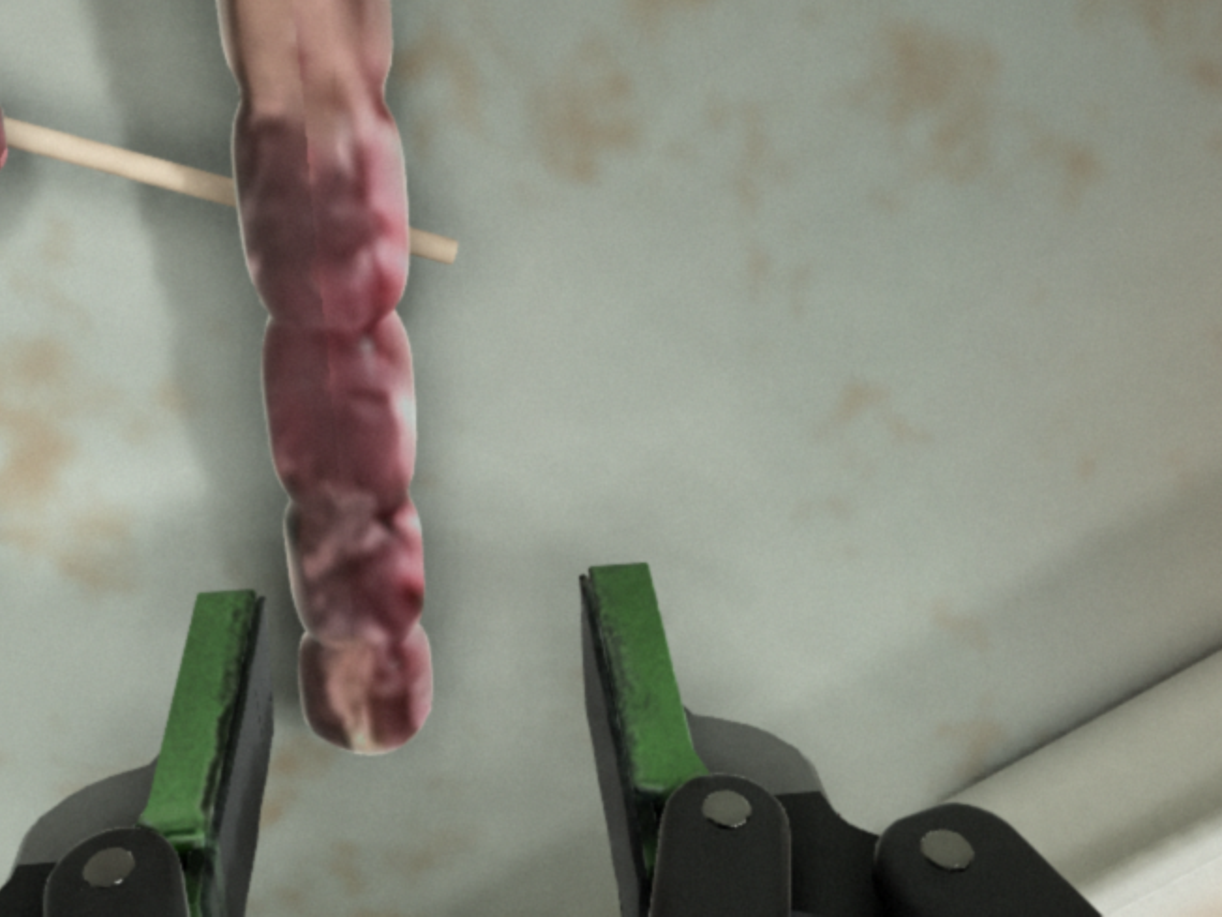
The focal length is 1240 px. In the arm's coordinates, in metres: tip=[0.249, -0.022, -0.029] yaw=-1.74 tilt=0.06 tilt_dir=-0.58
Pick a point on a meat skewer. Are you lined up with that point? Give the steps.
Meat skewer: at (323, 177)
Spot straight below the gripper: (415, 428)
Error right in the picture: about -0.009 m
Error up in the picture: about 0.054 m
Picture right, in the arm's axes = (cos(yaw), sin(yaw)) = (cos(-1.74), sin(-1.74)) = (-0.168, -0.986)
Picture up, in the arm's axes = (-sin(yaw), cos(yaw)) = (0.986, -0.168)
Move = error right * picture right + error up * picture up = -0.009 * (-0.168, -0.986) + 0.054 * (0.986, -0.168) = (0.055, 0.000) m
Goal = tip + move = (0.249, -0.022) + (0.055, 0.000) = (0.304, -0.022) m
Length of the move = sqrt(0.055^2 + 0.000^2) = 0.055 m
Lined up (within 0.02 m)? 0.055 >= 0.02, so no
